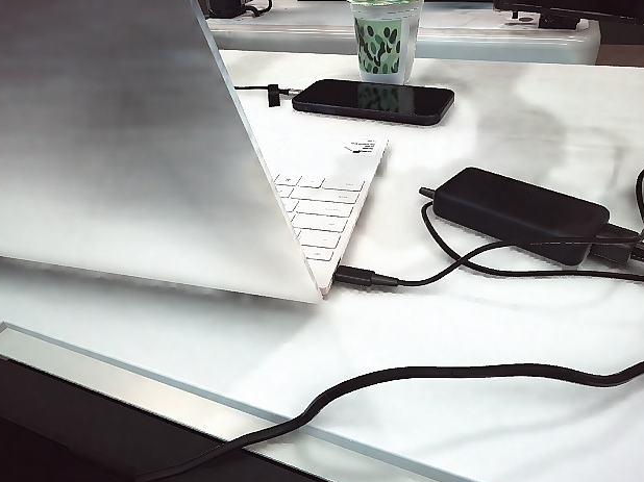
Of the two, the black phone @ (391, 108) and the spot at (8, 222), the one nearest the camera is the spot at (8, 222).
In camera coordinates, the spot at (539, 1) has a depth of 9in.
Of the spot at (55, 369) and the spot at (496, 145), the more remote from the camera is the spot at (496, 145).
The 3D distance between the black cable plug @ (349, 275) and the black phone @ (391, 108) comes to 10in.
A string stretched from the spot at (8, 222) to the spot at (497, 152) would measure 14in.
The direct distance between the spot at (496, 145) and the spot at (55, 369) works out to 15in.
The black cable plug @ (349, 275) appears at a camera distance of 11in.
